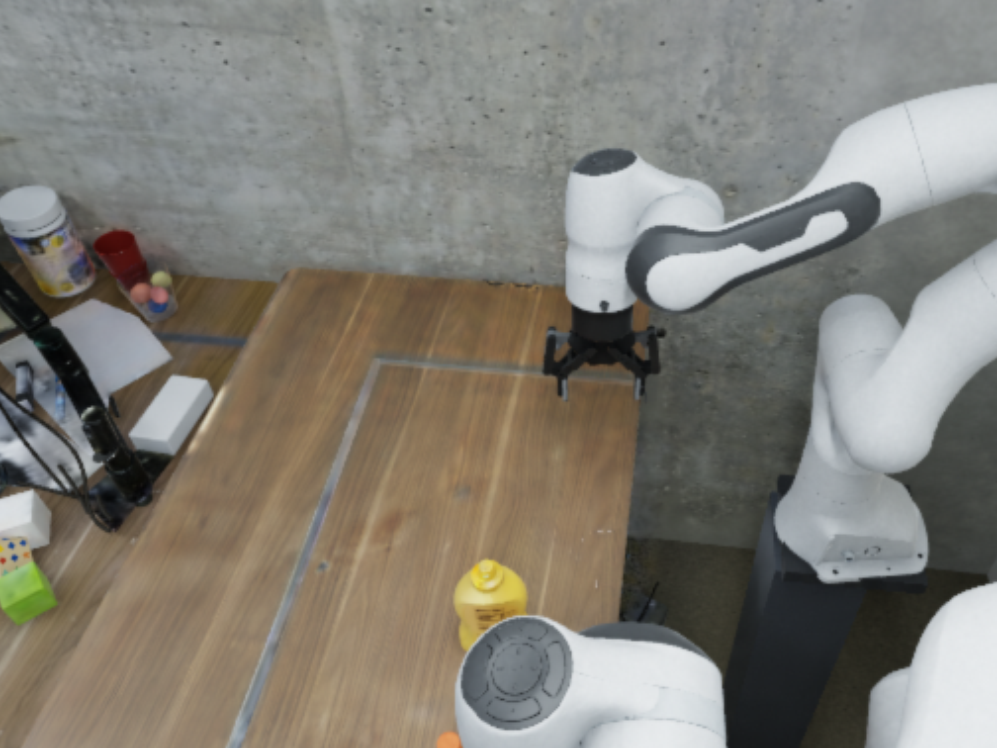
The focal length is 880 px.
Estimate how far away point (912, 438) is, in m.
1.00
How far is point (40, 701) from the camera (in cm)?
120.8
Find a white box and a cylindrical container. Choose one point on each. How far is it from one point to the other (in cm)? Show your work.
White box: at (153, 432), depth ≈ 149.2 cm
Cylindrical container: at (48, 232), depth ≈ 169.9 cm
Offset across the image ≈ 46.7 cm
Depth offset = 169.9 − 149.2 = 20.7 cm
Distance = √(offset across the image² + depth offset²) = √(46.7² + 20.7²) = 51.1 cm
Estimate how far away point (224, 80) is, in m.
1.52
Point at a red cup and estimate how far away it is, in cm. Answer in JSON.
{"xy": [119, 258], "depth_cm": 171.3}
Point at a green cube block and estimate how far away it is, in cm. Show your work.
Pixel: (16, 598)
Edges: (13, 571), (35, 615)
Apparent size = √((35 − 13)² + (615 − 571)²) = 49 px
Physical size ≈ 7.1 cm
Distance from the camera = focal length × physical size / apparent size = 880 × 7.1 / 49 = 127.5 cm
